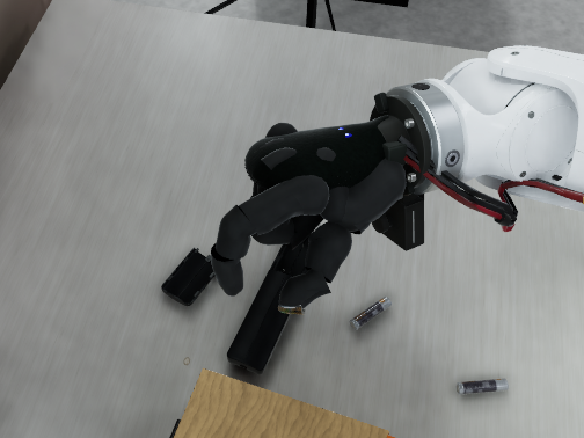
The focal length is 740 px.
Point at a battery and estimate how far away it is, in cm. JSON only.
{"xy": [469, 386], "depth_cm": 63.3}
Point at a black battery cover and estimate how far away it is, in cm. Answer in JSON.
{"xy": [192, 277], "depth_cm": 70.7}
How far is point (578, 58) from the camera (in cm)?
52.9
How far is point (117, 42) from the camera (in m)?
0.905
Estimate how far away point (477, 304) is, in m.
0.692
